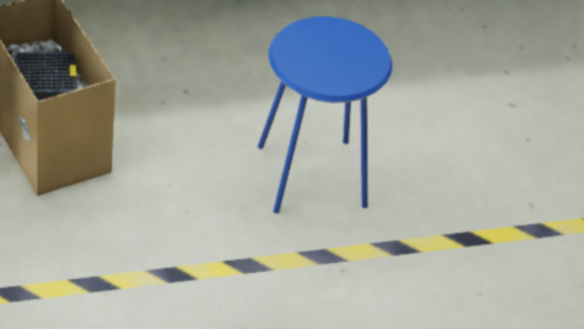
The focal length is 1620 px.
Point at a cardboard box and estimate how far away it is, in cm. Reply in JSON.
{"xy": [71, 123], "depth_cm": 414.1}
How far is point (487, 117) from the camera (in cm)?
458.5
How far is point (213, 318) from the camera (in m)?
3.984
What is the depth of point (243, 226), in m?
4.219
